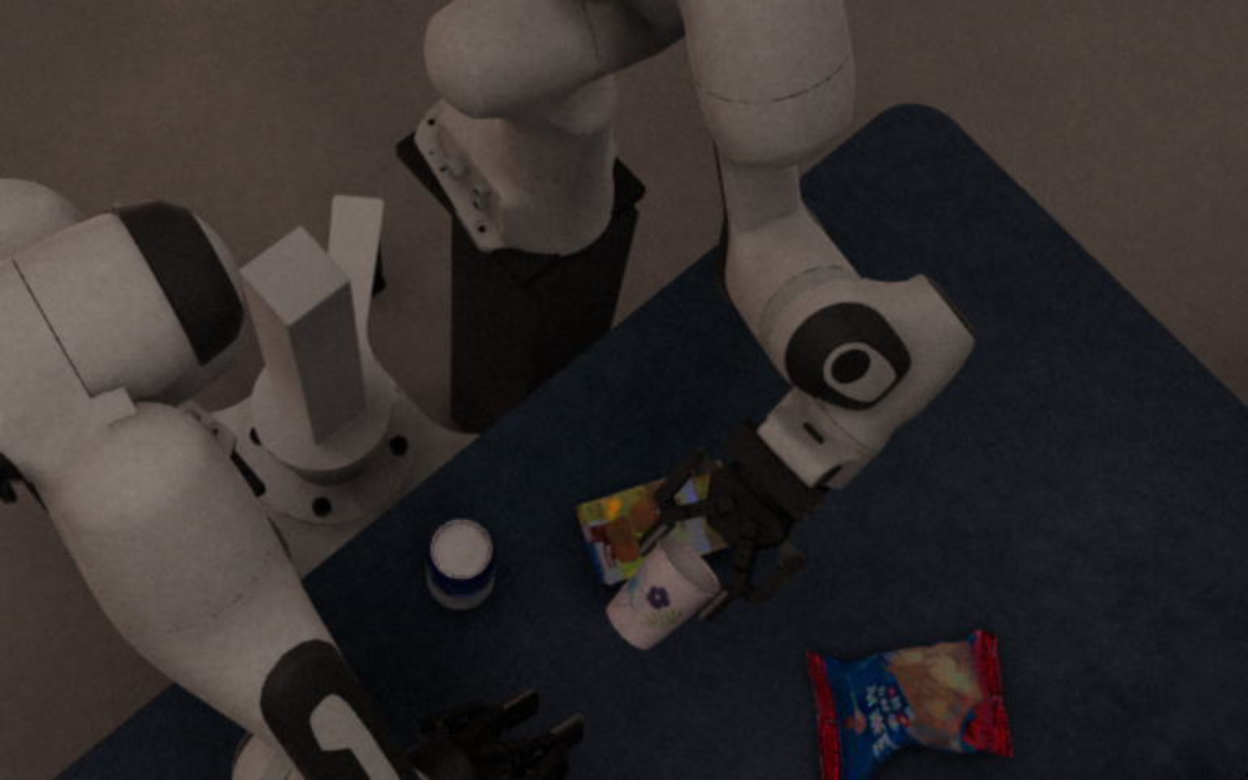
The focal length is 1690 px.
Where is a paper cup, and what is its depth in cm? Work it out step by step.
Location: (683, 592)
Endpoints: (620, 633), (698, 555)
Apparent size = sqrt((698 - 620)^2 + (633 - 555)^2) = 110 px
True size ≈ 10.2 cm
Depth = focal length * true size / apparent size = 1690 * 10.2 / 110 = 156.7 cm
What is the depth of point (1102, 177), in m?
2.687
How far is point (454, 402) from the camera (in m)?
2.367
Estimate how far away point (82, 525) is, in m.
0.938
